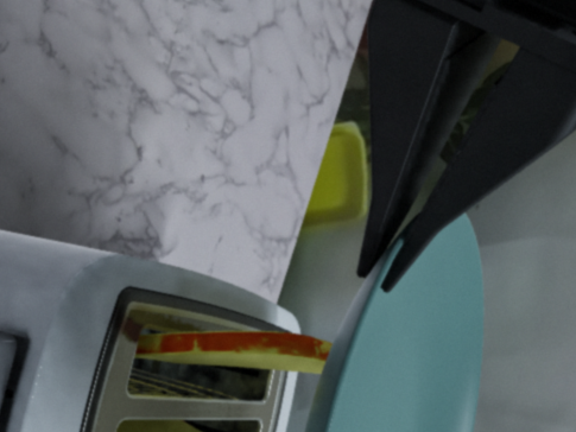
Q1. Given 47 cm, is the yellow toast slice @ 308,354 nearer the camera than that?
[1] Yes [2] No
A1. 1

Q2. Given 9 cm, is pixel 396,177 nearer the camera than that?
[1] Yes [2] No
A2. 2

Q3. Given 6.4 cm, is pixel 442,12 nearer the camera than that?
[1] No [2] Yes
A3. 1

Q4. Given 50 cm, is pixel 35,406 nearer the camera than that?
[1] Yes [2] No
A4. 1

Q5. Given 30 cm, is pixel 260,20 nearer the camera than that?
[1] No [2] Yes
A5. 1

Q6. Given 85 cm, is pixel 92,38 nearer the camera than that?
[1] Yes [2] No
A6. 1

